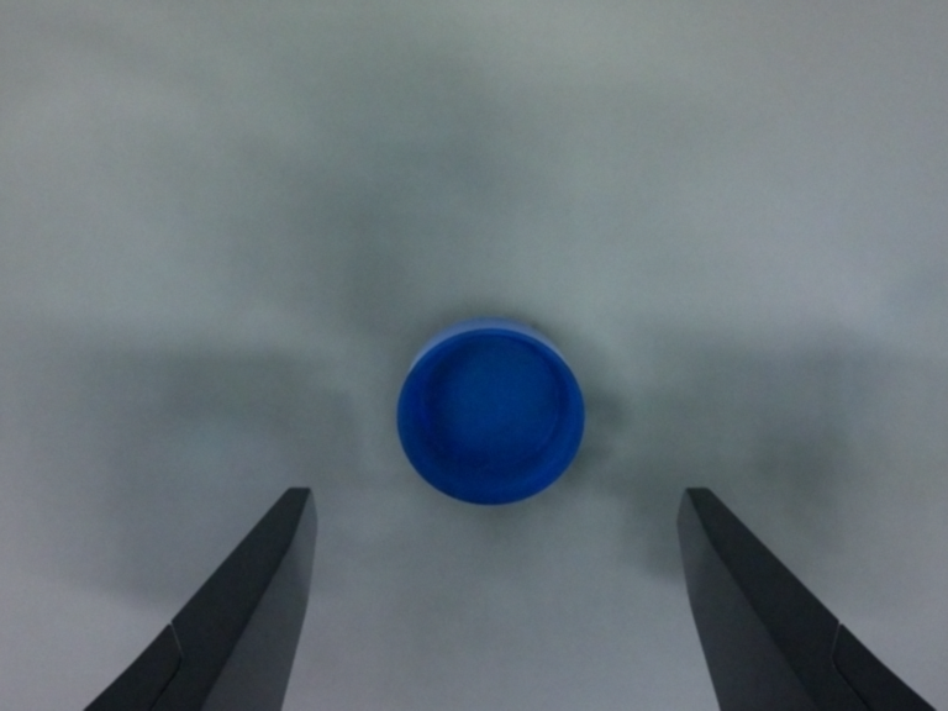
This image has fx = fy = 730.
- How far does the hand have to reach forward to get level with the blue bottle cap seen at [521, 432]?
- Approximately 0.032 m.
- Hey, is the spot at [498, 412] within 0.02 m of your fingertips right now? (yes/no)
- No.
- For the blue bottle cap seen at [521, 432], what's the left/right correction for the gripper?
- 0.006 m right.
- How far are you from the spot at [452, 459]? Measure from the fingertips.
- Approximately 0.035 m.
- you're the gripper. is the spot at [459, 472] less than 0.01 m from your fingertips? (yes/no)
- No.
